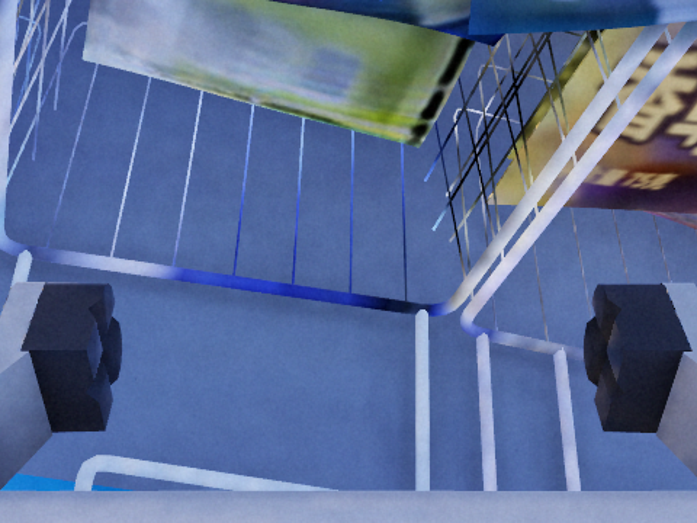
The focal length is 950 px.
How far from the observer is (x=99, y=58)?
0.414 meters

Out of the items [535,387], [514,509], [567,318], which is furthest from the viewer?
[567,318]

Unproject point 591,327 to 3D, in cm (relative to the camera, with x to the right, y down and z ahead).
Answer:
(3.9, 1.1, 15.5)

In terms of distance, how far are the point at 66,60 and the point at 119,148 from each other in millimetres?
63

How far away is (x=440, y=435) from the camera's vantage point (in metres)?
0.388

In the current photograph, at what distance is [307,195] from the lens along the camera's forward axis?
45.4 cm

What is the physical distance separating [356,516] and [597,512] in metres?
0.026

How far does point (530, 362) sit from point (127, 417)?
0.596ft

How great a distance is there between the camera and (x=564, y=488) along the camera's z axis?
15.32 inches

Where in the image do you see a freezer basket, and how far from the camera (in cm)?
(498,241), 35.5 cm

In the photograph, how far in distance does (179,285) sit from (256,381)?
5.4cm

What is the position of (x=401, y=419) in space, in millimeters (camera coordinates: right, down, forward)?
(21, 64, 387)

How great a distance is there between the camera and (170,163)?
17.32 inches

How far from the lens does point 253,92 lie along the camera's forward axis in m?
0.419

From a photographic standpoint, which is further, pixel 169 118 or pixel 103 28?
pixel 169 118

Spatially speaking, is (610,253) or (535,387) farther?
(610,253)

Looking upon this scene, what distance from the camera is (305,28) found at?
1.283 feet

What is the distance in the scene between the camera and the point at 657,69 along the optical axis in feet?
0.932
